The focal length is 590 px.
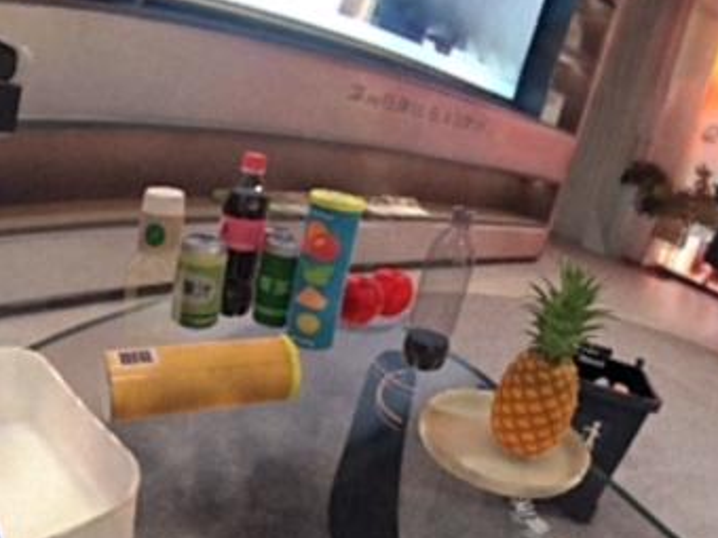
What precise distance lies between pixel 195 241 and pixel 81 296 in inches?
44.07

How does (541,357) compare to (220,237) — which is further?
(220,237)

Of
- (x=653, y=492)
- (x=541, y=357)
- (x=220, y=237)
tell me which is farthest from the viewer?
(x=653, y=492)

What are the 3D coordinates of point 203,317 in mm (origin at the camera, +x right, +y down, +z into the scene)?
(-204, 58, 760)

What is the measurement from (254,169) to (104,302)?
1187 millimetres

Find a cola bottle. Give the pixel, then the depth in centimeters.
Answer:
[248, 190], 77.6 centimeters

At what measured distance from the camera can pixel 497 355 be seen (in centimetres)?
197.5

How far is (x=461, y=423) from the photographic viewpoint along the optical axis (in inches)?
25.96

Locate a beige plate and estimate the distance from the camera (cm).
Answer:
[490,465], 58.2 cm

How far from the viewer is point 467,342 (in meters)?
2.034

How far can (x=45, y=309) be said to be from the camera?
1.601 meters

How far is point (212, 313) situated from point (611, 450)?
808mm

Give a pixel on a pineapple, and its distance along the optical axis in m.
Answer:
[522, 404], 0.580 m

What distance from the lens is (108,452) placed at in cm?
39.3

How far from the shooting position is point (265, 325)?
2.667ft

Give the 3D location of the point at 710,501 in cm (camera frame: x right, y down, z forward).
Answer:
(91.7, 59.1, 127.0)

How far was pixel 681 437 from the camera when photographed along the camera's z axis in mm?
1617

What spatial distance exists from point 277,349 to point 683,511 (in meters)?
1.170

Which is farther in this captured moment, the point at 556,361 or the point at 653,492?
the point at 653,492

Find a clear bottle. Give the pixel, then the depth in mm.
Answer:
(163,294), 609 mm

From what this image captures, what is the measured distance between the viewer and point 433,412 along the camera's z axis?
0.667 meters

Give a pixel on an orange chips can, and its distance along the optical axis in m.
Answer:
(144, 372), 0.524 m
